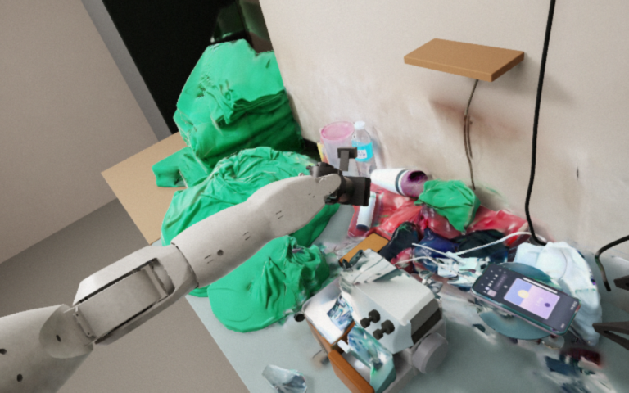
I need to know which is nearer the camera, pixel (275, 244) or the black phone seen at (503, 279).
black phone seen at (503, 279)
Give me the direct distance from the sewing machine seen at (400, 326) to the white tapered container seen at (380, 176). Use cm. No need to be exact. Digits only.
54
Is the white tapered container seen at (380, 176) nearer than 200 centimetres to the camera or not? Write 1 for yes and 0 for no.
1
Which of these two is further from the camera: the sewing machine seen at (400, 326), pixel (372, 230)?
pixel (372, 230)
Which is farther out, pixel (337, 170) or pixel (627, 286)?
pixel (337, 170)
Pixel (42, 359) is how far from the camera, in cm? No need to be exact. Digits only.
43
